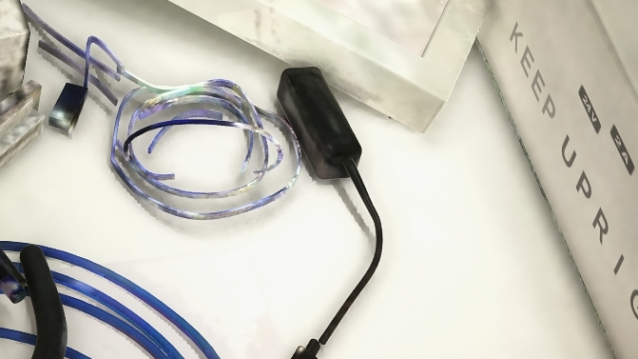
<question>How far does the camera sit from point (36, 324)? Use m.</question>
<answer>0.924m</answer>
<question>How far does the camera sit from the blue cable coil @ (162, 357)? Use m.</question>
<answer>0.930m</answer>
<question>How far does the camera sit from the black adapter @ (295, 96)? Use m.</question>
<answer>1.050m</answer>
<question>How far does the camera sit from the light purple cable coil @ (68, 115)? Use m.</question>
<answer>1.020m</answer>
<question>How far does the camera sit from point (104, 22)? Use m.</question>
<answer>1.086m</answer>
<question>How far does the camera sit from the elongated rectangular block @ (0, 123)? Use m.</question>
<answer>0.986m</answer>
